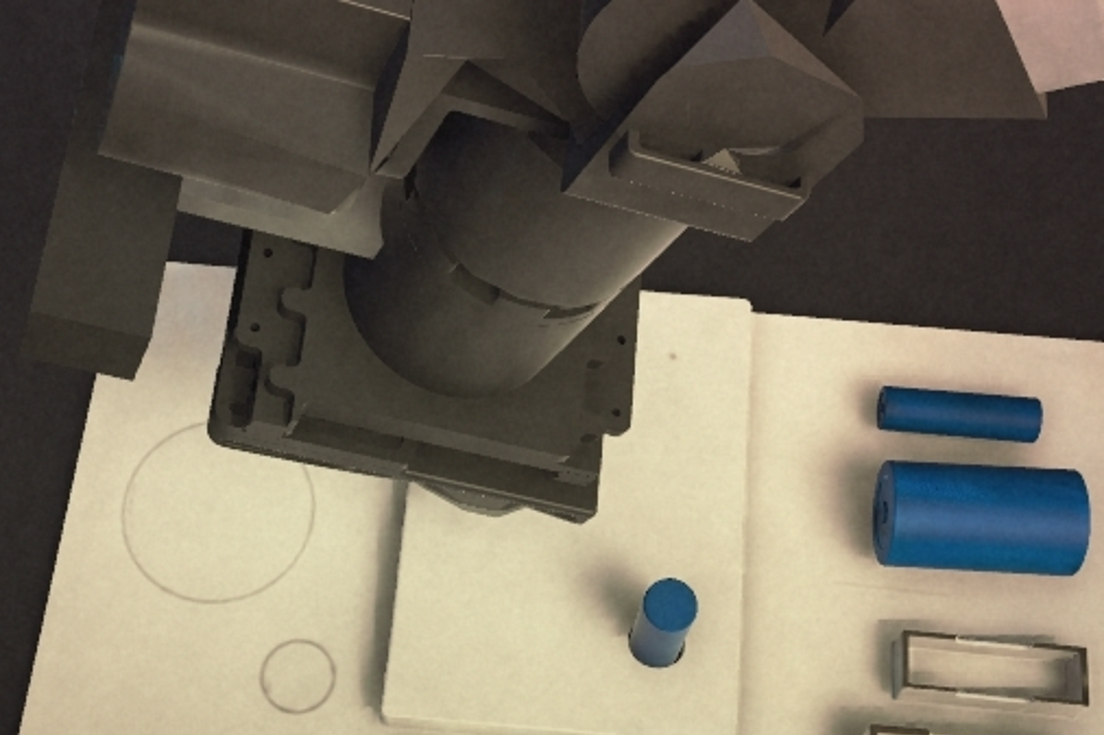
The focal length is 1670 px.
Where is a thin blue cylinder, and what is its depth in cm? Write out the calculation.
Position in the image: (954, 404)
Edges: (877, 407), (1042, 421)
Span in pixels = √((1042 - 877)² + (421 - 407)²) = 166 px
Actual span ≈ 5.1 cm
Depth = focal length · actual span / span in pixels = 1670 · 5.1 / 166 = 51.3 cm
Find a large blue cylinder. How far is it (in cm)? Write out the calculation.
Position in the image: (1011, 522)
Edges: (873, 512), (1090, 523)
Span in pixels = √((1090 - 873)² + (523 - 512)²) = 217 px
Actual span ≈ 6.3 cm
Depth = focal length · actual span / span in pixels = 1670 · 6.3 / 217 = 48.5 cm
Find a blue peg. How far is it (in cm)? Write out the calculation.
Position in the image: (657, 644)
Edges: (639, 611), (686, 633)
Span in pixels = √((686 - 639)² + (633 - 611)²) = 52 px
Actual span ≈ 1.5 cm
Depth = focal length · actual span / span in pixels = 1670 · 1.5 / 52 = 48.2 cm
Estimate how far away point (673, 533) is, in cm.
52.0
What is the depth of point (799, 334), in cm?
56.1
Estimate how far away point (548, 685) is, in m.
0.50
